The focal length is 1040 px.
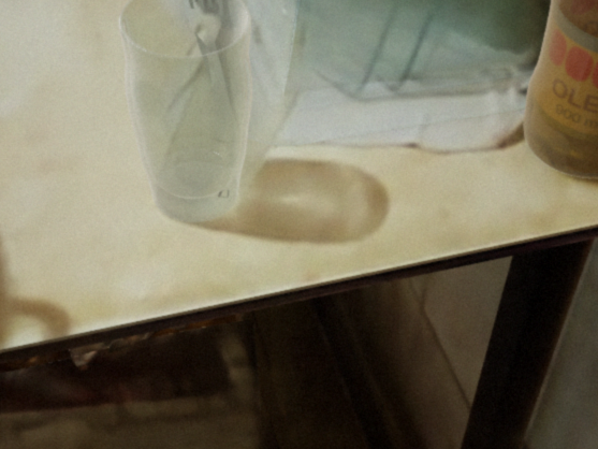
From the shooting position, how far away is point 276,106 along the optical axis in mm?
667

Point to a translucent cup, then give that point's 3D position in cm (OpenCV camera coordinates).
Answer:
(202, 112), at (-4.9, -5.7, 53.1)

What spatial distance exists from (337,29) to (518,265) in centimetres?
30.4

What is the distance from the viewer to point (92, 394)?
47.94 inches

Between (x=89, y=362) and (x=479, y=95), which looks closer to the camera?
(x=479, y=95)

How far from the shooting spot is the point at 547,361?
3.012ft

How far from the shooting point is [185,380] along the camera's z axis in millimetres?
1245

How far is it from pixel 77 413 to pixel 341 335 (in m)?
0.44

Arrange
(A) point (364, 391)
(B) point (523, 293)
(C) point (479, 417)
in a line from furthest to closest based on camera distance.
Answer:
(A) point (364, 391)
(C) point (479, 417)
(B) point (523, 293)

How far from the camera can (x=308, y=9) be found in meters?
0.64

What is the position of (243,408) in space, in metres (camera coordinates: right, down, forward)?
(-0.071, 0.233, 1.315)

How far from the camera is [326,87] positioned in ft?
2.21

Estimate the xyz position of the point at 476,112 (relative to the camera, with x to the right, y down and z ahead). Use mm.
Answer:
(115, -73, 673)

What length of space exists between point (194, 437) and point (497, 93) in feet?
2.57

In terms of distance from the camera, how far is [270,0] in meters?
0.69

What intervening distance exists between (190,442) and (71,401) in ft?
0.62

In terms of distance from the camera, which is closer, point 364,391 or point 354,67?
point 354,67

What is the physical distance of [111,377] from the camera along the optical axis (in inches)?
47.53
